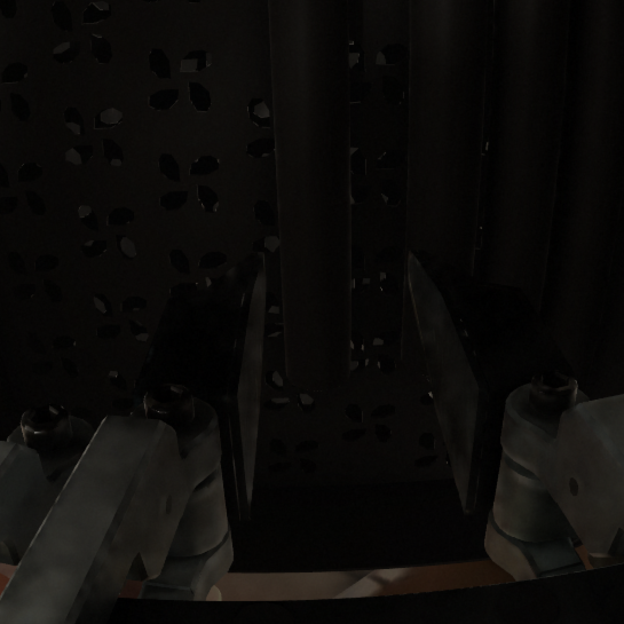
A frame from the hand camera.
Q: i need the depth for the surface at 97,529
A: 5.1 centimetres
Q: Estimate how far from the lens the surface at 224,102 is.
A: 17.6 centimetres
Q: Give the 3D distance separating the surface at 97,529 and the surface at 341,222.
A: 13.4 centimetres
